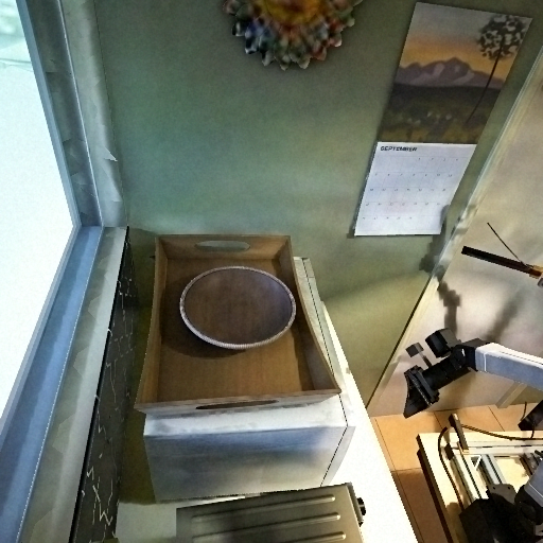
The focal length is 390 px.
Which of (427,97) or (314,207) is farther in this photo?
(314,207)

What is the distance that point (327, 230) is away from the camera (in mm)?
1230

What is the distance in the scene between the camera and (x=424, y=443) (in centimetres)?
121.4

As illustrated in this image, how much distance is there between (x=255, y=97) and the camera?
36.71 inches

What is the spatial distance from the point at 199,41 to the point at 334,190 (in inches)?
20.49

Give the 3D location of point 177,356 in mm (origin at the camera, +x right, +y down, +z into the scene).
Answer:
(-192, 175, 797)

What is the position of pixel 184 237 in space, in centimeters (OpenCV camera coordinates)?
(-22.9, -9.0, 101.9)

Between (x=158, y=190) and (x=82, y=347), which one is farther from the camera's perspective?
(x=158, y=190)

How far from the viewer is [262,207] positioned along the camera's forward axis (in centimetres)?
113.5

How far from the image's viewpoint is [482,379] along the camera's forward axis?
206.5cm

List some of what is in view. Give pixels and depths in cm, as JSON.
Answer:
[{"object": "wall calendar", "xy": [408, 168], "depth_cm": 111.5}, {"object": "brown bowl", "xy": [230, 322], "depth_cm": 87.1}]

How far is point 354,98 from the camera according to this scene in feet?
3.194

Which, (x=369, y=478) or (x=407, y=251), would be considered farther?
(x=407, y=251)

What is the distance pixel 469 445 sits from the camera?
117.6 cm

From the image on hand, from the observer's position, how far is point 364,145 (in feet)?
3.484

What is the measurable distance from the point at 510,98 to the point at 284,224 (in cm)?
69.6

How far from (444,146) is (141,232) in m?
0.894

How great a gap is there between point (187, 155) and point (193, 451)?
2.273 ft
